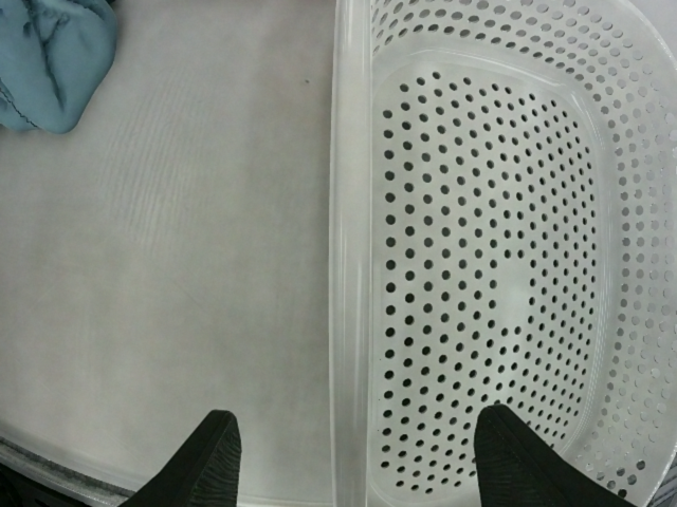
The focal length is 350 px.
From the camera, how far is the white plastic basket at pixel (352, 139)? approximately 3 inches
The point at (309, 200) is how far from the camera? approximately 7 inches
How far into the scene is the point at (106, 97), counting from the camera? approximately 6 inches
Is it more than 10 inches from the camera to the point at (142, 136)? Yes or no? no
